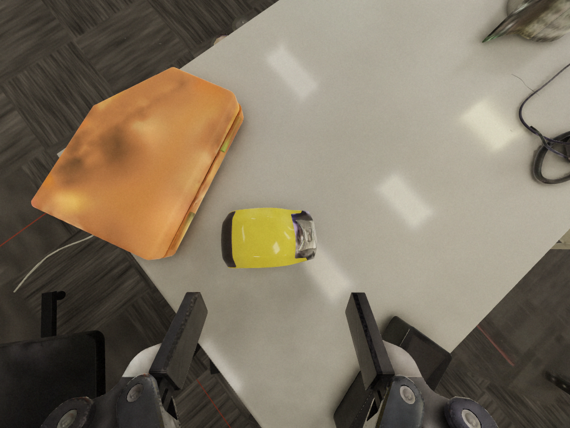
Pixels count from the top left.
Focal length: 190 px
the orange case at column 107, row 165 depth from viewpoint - 18.6 centimetres
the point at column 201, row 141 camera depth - 19.1 centimetres
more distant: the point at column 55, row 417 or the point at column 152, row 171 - The point at column 152, row 171
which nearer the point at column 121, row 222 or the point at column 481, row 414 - The point at column 481, row 414
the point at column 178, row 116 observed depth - 19.4 centimetres
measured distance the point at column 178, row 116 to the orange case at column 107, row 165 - 8.2 centimetres
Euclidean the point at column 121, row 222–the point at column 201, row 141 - 10.6 centimetres
